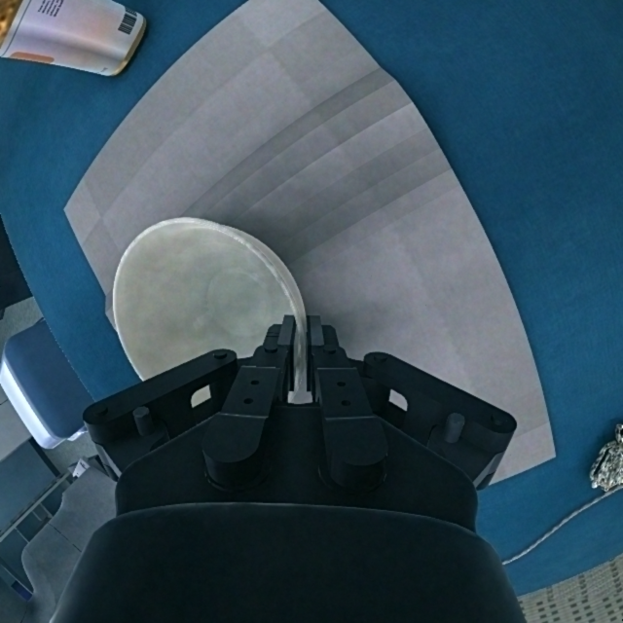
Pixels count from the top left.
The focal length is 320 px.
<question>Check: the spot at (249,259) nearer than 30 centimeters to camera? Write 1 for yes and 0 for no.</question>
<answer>1</answer>
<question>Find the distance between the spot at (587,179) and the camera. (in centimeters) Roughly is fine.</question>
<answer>14 centimeters</answer>
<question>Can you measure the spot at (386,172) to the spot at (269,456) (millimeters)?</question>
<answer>159 millimeters</answer>
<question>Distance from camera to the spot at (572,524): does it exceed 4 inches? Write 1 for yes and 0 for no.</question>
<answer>1</answer>
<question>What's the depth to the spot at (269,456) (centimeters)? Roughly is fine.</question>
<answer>7 centimeters</answer>
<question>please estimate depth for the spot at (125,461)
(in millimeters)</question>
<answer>67 millimeters</answer>
